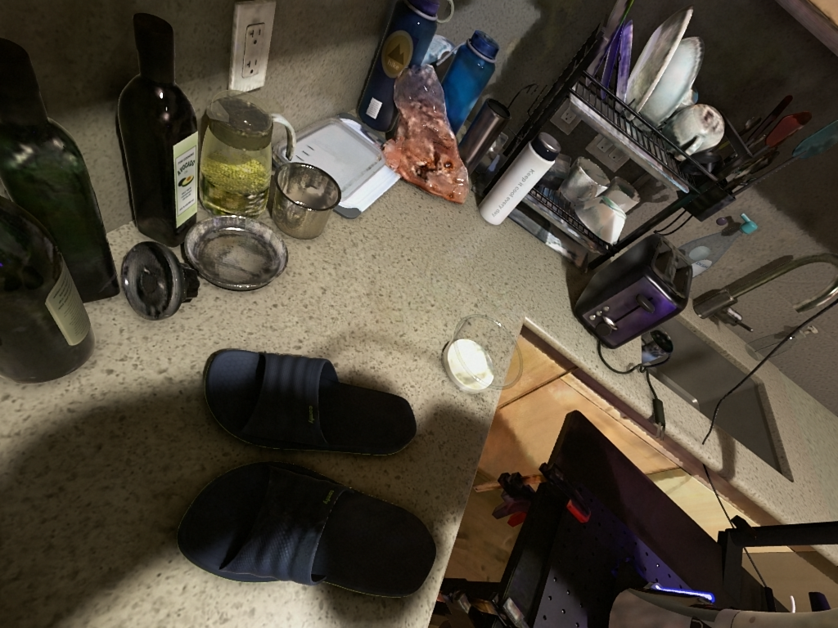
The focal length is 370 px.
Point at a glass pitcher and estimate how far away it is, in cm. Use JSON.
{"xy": [230, 153], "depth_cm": 48.3}
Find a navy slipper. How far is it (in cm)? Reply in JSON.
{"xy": [290, 413], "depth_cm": 41.8}
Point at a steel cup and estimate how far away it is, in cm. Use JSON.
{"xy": [295, 186], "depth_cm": 63.2}
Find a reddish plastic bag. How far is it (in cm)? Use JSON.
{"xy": [438, 171], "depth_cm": 84.5}
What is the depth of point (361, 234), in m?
0.698
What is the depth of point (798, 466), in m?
1.002
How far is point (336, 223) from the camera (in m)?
0.683
